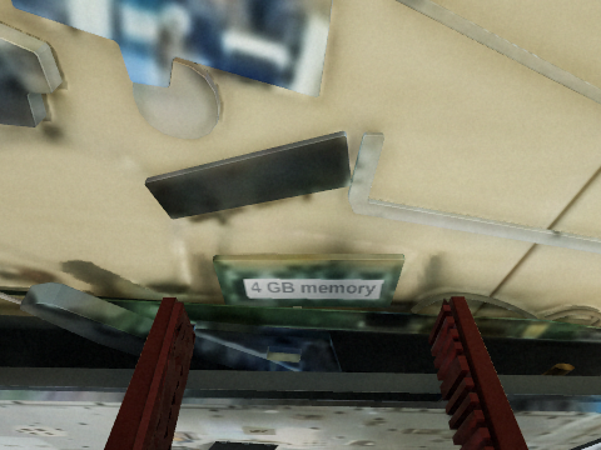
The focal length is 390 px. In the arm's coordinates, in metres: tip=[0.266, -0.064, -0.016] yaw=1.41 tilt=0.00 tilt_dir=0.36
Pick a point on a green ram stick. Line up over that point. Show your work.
Green ram stick: pixel (301, 274)
Spot straight below the gripper: (312, 265)
Gap right in the picture: about -0.004 m
Gap up in the picture: about -0.006 m
Picture right, in the arm's axes = (cos(yaw), sin(yaw)) = (cos(1.41), sin(1.41)) = (0.160, 0.987)
Picture up, in the arm's axes = (-sin(yaw), cos(yaw)) = (-0.987, 0.160)
Move = gap right * picture right + gap up * picture up = -0.004 * (0.160, 0.987) + (-0.006) * (-0.987, 0.160) = (0.005, -0.005) m
Goal = tip + move = (0.266, -0.064) + (0.005, -0.005) = (0.271, -0.069) m
Distance to move = sqrt(0.005^2 + (-0.005)^2) = 0.007 m
Lined up before moving (within 0.02 m)? 0.007 < 0.02, so yes
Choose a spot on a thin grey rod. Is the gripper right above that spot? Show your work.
Thin grey rod: pixel (501, 44)
Spot straight below the gripper: (312, 265)
Gap right in the picture: about 0.041 m
Gap up in the picture: about 0.076 m
Picture right, in the arm's axes = (cos(yaw), sin(yaw)) = (cos(1.41), sin(1.41)) = (0.160, 0.987)
Picture up, in the arm's axes = (-sin(yaw), cos(yaw)) = (-0.987, 0.160)
Move = gap right * picture right + gap up * picture up = 0.041 * (0.160, 0.987) + 0.076 * (-0.987, 0.160) = (-0.068, 0.053) m
Goal = tip + move = (0.266, -0.064) + (-0.068, 0.053) = (0.198, -0.011) m
Distance to move = sqrt((-0.068)^2 + 0.053^2) = 0.086 m
Lined up (within 0.02 m)? 0.086 >= 0.02, so no
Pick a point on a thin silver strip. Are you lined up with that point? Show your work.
Thin silver strip: pixel (427, 216)
Spot straight below the gripper: (312, 265)
Gap right in the picture: about 0.037 m
Gap up in the picture: about 0.023 m
Picture right, in the arm's axes = (cos(yaw), sin(yaw)) = (cos(1.41), sin(1.41)) = (0.160, 0.987)
Picture up, in the arm's axes = (-sin(yaw), cos(yaw)) = (-0.987, 0.160)
Move = gap right * picture right + gap up * picture up = 0.037 * (0.160, 0.987) + 0.023 * (-0.987, 0.160) = (-0.017, 0.040) m
Goal = tip + move = (0.266, -0.064) + (-0.017, 0.040) = (0.249, -0.024) m
Distance to move = sqrt((-0.017)^2 + 0.040^2) = 0.043 m
Lined up (within 0.02 m)? 0.043 >= 0.02, so no
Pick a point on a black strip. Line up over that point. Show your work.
Black strip: pixel (244, 183)
Spot straight below the gripper: (312, 265)
Gap right in the picture: about -0.020 m
Gap up in the picture: about 0.037 m
Picture right, in the arm's axes = (cos(yaw), sin(yaw)) = (cos(1.41), sin(1.41)) = (0.160, 0.987)
Picture up, in the arm's axes = (-sin(yaw), cos(yaw)) = (-0.987, 0.160)
Move = gap right * picture right + gap up * picture up = -0.020 * (0.160, 0.987) + 0.037 * (-0.987, 0.160) = (-0.040, -0.014) m
Goal = tip + move = (0.266, -0.064) + (-0.040, -0.014) = (0.226, -0.078) m
Distance to move = sqrt((-0.040)^2 + (-0.014)^2) = 0.042 m
Lined up before moving (within 0.02 m)? 0.042 >= 0.02, so no
